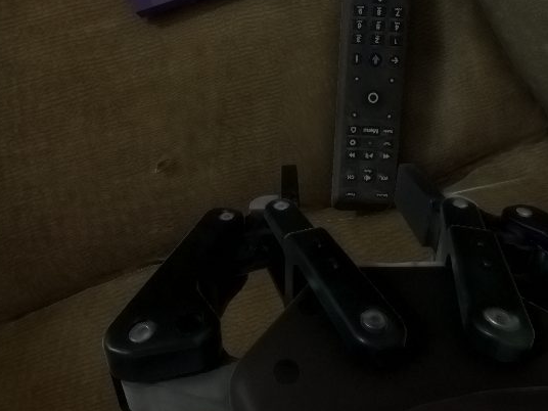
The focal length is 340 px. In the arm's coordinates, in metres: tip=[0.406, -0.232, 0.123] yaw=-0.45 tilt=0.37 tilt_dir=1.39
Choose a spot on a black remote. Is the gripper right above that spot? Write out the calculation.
Black remote: pixel (376, 138)
Going straight down, the gripper lands at: (334, 168)
Offset right in the picture ~ 0.030 m
Offset up in the picture ~ 0.022 m
Picture right, in the arm's axes = (cos(yaw), sin(yaw)) = (cos(-0.45), sin(-0.45)) = (0.900, -0.435)
Picture up, in the arm's axes = (-sin(yaw), cos(yaw)) = (0.435, 0.900)
Move = offset right * picture right + offset up * picture up = 0.030 * (0.900, -0.435) + 0.022 * (0.435, 0.900) = (0.037, 0.007) m
Target = tip + move = (0.406, -0.232) + (0.037, 0.007) = (0.443, -0.225) m
Length of the move = sqrt(0.037**2 + 0.007**2) = 0.038 m
Lined up (within 0.02 m)? 0.038 >= 0.02, so no
